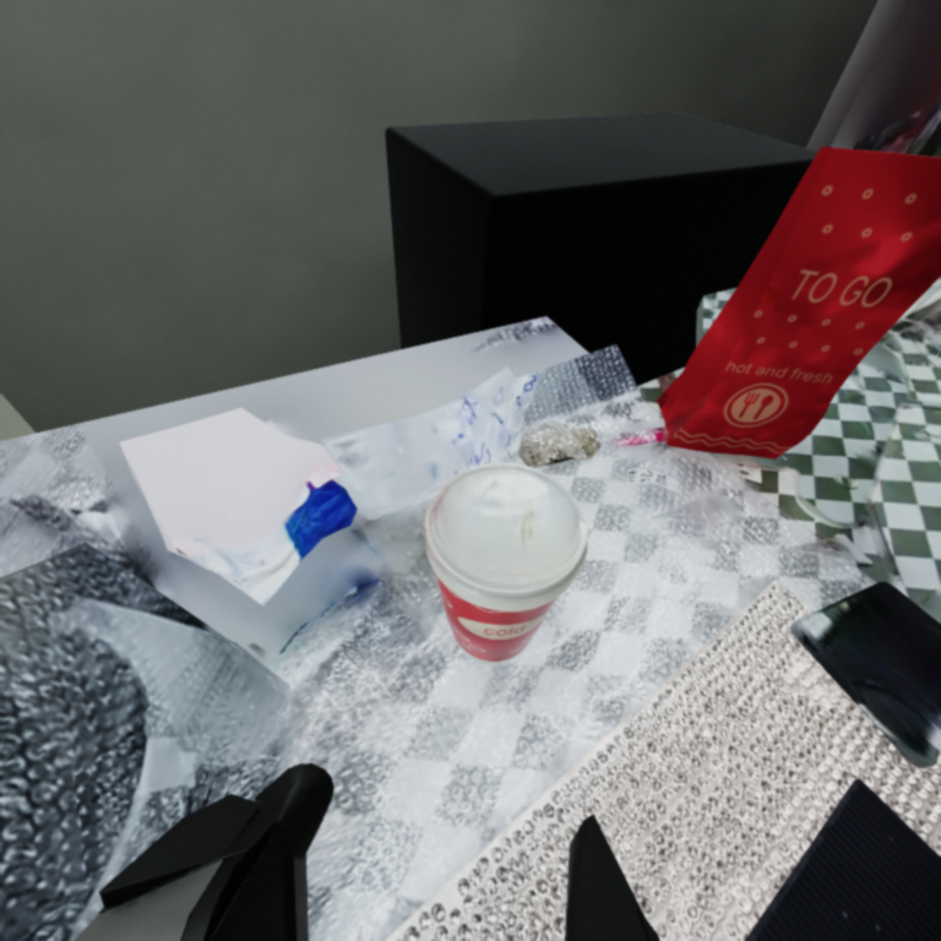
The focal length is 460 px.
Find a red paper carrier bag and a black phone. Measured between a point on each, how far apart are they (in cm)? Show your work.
Red paper carrier bag: pixel (874, 207), depth: about 30.3 cm
Black phone: pixel (865, 635), depth: about 31.5 cm
Gap in the image plane: about 28.9 cm
Depth gap = 31.5 - 30.3 = 1.2 cm
Total distance = sqrt(gap in the image plane^2 + depth gap^2) = sqrt(28.9^2 + 1.2^2) = 28.9 cm
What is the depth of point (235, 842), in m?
0.065
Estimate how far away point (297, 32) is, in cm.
100.9
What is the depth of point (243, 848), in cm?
6.4
